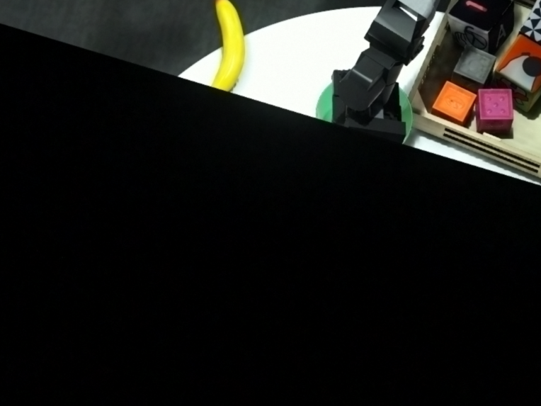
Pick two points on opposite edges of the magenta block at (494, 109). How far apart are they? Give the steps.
True size: about 7.4 cm
Edge pixels: (494, 89), (494, 133)
Size in the image = 133 - 89 = 44 px
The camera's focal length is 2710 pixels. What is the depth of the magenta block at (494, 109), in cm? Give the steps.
Distance = focal length * true size / size in the image = 2710 * 7.4 / 44 = 455.8 cm
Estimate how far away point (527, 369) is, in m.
2.593
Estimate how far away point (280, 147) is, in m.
2.305
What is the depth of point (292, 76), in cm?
435.5
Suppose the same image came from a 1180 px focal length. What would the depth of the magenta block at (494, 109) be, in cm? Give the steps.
Distance = focal length * true size / size in the image = 1180 * 7.4 / 44 = 198.5 cm
